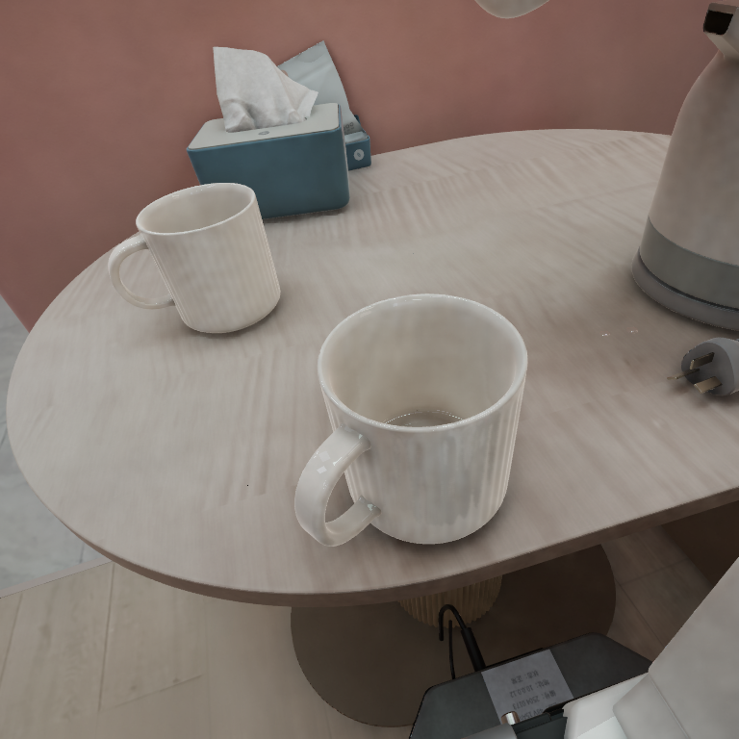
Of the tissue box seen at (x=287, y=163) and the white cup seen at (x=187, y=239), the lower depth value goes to the white cup.
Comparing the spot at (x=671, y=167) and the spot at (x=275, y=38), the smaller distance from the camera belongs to the spot at (x=671, y=167).
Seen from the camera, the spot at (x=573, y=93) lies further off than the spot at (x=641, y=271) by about 0.35 m.
